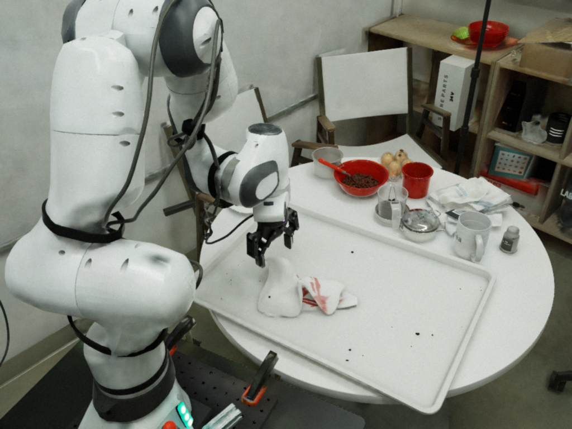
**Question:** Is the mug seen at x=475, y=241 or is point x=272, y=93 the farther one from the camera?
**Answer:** point x=272, y=93

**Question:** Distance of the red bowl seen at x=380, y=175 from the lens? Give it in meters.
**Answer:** 1.61

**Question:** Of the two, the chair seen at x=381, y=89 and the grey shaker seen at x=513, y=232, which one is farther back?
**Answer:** chair

